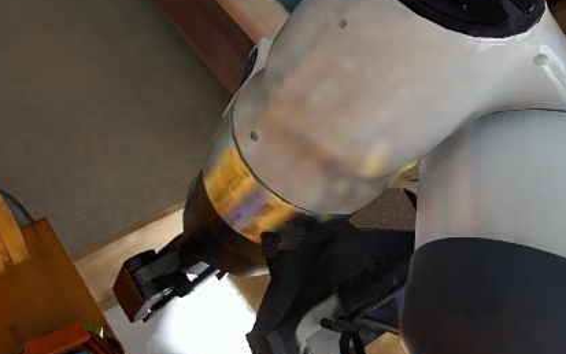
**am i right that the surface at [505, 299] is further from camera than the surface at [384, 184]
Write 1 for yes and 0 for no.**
0

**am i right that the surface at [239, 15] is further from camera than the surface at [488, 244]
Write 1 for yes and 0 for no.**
1

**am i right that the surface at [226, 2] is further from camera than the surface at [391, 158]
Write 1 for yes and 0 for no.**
1

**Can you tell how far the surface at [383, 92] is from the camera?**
Roughly 265 mm from the viewpoint.

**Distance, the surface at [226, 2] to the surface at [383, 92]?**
Straight line: 1372 mm.

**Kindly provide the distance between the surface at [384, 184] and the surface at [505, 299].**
I'd say 107 mm.

